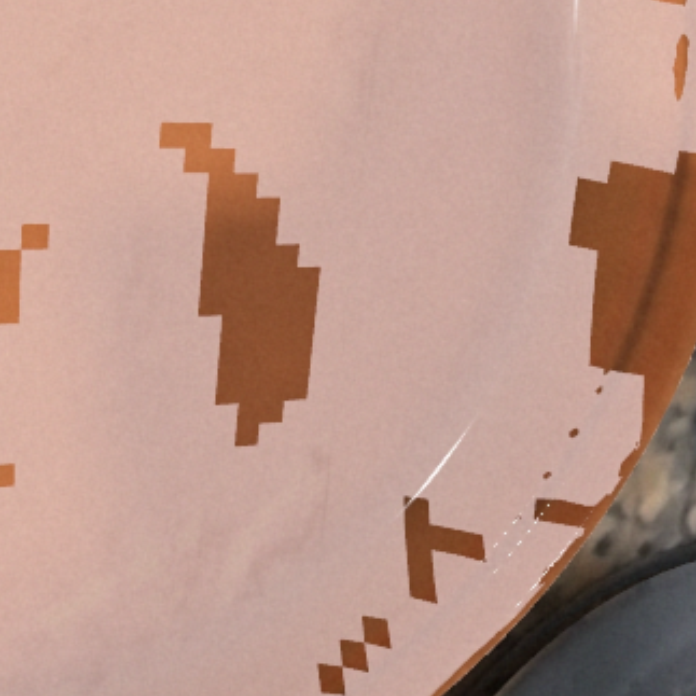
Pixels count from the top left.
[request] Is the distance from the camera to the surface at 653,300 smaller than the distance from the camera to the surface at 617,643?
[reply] Yep
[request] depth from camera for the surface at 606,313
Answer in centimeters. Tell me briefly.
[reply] Seen from the camera, the surface at 606,313 lies at a depth of 25.4 cm.
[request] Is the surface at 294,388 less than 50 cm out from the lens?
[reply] Yep
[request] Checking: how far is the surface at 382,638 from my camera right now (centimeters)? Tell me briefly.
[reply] The estimated depth of the surface at 382,638 from the camera is 26.4 cm.
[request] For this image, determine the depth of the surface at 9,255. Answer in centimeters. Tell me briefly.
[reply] Seen from the camera, the surface at 9,255 lies at a depth of 22.4 cm.
